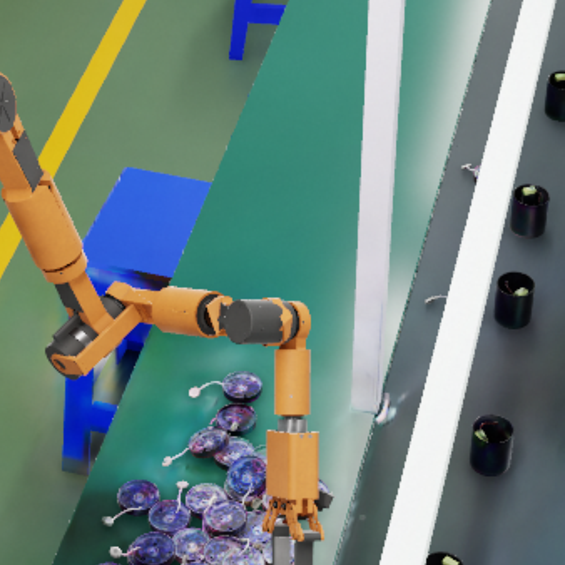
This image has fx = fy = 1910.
what depth is the spot at (415, 132) at
(in m) Tell me briefly.
Answer: Roughly 3.46 m from the viewpoint.
Along the viewing direction, how far away is the spot at (49, 331)? (in m) Tell me briefly.
Answer: About 4.23 m from the camera.
Q: distance between the spot at (244, 288) and the spot at (432, 564)? (in m) Tell me briefly.
Answer: 0.68 m
Say the depth of the spot at (293, 373). (in m) Answer in a sentence.
Answer: The camera is 2.33 m from the spot at (293, 373).
distance from camera to the spot at (74, 532)? (in m) Tell me briefly.
Answer: Maybe 2.73 m.
I'd like to know the distance between the spot at (49, 331) and the spot at (74, 532). (in m) Tell me briefly.
Answer: ~1.53 m
which of the spot at (244, 288) and the spot at (432, 564) does the camera see from farther away
Tell me briefly.
Answer: The spot at (244, 288), I'd say.
how far is it the spot at (415, 132) to the spot at (549, 157)
(in m) Answer in a sentence.
Answer: They're about 0.24 m apart.
